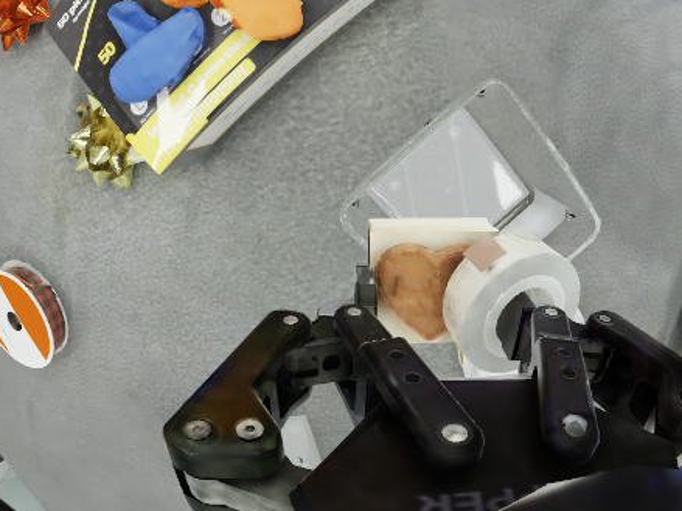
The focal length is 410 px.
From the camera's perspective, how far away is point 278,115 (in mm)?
246

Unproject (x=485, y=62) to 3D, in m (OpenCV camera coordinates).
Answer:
(0.091, -0.121, 0.228)

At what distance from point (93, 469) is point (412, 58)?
0.549m

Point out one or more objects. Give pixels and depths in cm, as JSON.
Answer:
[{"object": "tartan ribbon spool", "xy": [31, 297], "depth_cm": 27.9}]

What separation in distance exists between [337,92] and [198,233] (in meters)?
0.136

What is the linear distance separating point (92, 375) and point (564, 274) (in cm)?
39.5

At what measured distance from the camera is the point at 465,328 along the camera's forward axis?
13.7 cm

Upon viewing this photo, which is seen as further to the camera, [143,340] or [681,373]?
[143,340]

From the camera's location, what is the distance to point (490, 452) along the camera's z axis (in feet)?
0.234

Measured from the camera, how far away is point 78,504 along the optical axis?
0.440 metres

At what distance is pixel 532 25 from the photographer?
0.216 metres

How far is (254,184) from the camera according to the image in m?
0.263

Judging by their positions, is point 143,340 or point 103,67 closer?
point 103,67

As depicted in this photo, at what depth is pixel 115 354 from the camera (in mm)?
324

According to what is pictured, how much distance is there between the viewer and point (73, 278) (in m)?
0.299

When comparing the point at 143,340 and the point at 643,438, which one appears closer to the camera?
the point at 643,438

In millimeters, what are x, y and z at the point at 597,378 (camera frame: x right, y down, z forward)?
(84, 43, 114)

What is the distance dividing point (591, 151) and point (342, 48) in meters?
0.183
